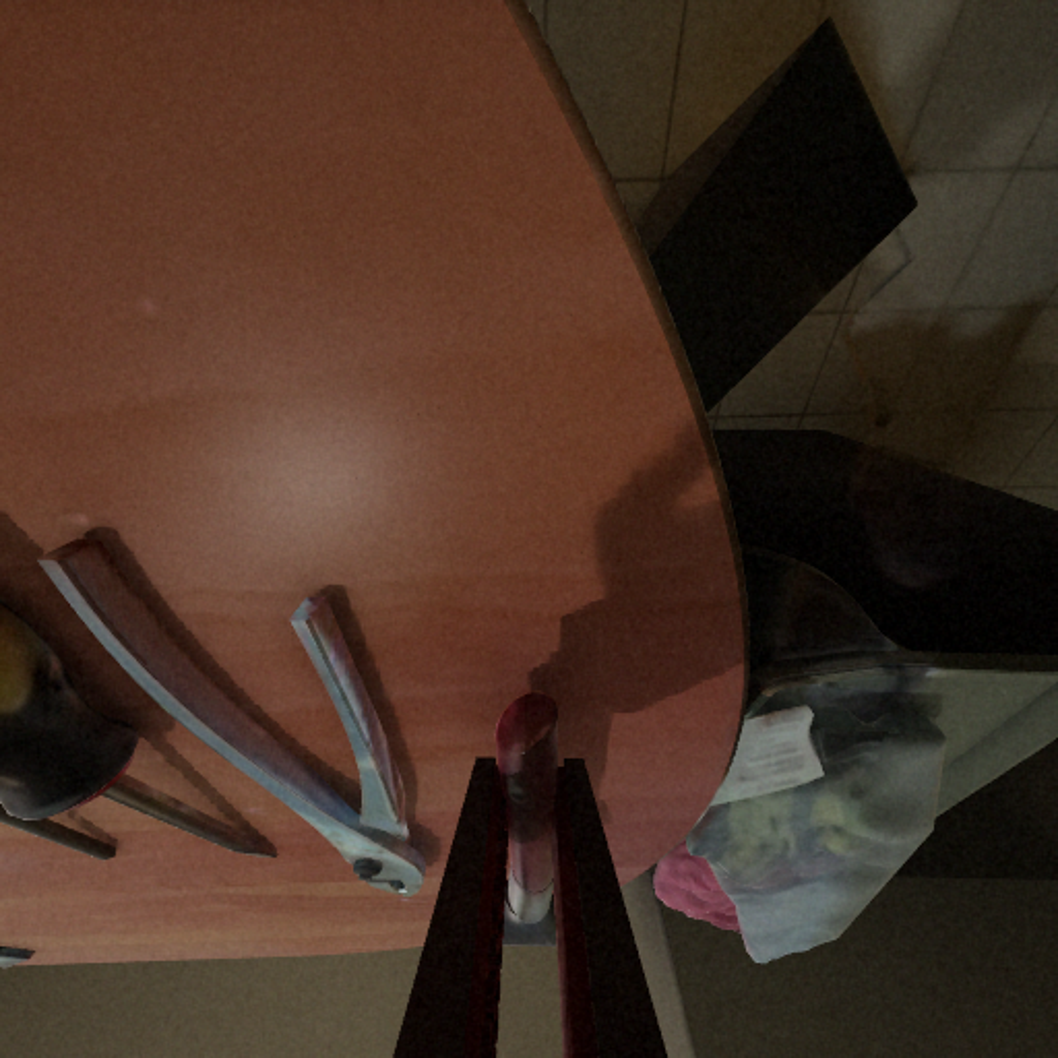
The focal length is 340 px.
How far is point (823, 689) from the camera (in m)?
0.194
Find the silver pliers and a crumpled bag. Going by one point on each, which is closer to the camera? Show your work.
Silver pliers: at (170, 687), depth ≈ 8.2 cm
Crumpled bag: at (796, 875), depth ≈ 18.3 cm
Compare the depths: 8.2 < 18.3
Answer: silver pliers
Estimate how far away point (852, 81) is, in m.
0.286
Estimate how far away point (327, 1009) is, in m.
1.056
